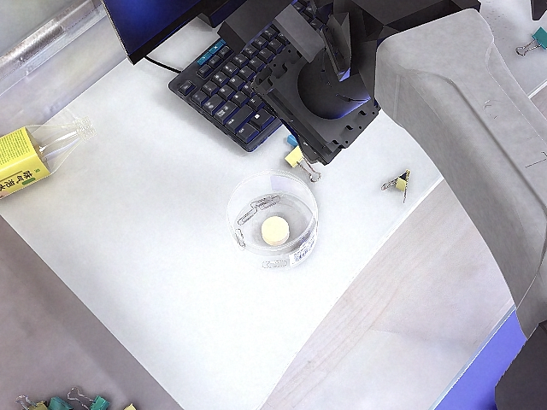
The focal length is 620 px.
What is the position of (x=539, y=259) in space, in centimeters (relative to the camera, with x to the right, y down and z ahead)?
(11.9, 2.4, 27.8)

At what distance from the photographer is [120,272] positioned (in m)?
0.72

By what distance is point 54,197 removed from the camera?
30.52 inches

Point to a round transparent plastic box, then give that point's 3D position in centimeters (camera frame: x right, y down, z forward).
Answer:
(259, 185), at (-1.7, -2.3, 73.0)

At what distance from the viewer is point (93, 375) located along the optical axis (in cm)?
72.8

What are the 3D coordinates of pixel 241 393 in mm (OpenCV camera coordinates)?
(-34, 198, 656)

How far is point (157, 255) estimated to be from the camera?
0.73 meters

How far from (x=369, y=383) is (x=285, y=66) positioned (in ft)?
1.24

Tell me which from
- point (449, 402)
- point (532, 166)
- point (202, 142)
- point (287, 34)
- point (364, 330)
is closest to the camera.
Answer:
point (532, 166)

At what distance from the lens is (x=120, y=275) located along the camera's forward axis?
72.4 cm

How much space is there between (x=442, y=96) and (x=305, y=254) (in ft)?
1.29

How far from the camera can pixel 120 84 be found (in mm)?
846

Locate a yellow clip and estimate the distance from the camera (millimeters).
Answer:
(295, 156), 764 millimeters

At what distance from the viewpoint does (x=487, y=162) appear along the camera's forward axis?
0.31m

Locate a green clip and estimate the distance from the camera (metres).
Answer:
[103,403], 0.702 metres

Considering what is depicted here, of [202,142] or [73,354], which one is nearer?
[73,354]

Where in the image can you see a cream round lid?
(279, 233)

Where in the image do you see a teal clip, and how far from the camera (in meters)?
(541, 32), 0.822 meters

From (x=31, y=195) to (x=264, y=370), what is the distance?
0.37m

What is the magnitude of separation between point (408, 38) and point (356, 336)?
1.494 feet

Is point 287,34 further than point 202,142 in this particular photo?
No

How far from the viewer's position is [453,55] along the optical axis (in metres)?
0.34
